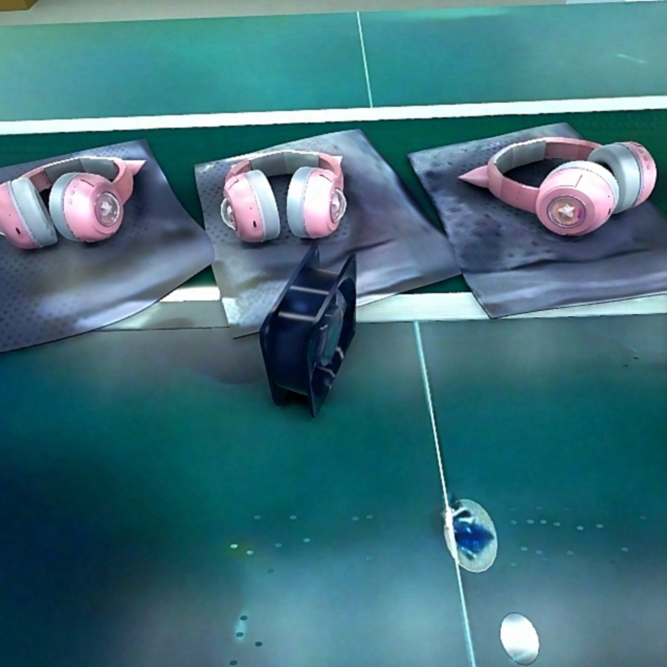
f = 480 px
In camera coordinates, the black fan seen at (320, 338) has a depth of 0.44 m.
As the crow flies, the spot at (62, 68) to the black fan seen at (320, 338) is 1.00 m.
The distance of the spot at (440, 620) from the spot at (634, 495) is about 0.21 m.
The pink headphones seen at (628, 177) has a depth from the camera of 0.59 m.
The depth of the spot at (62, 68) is 1.03 m.
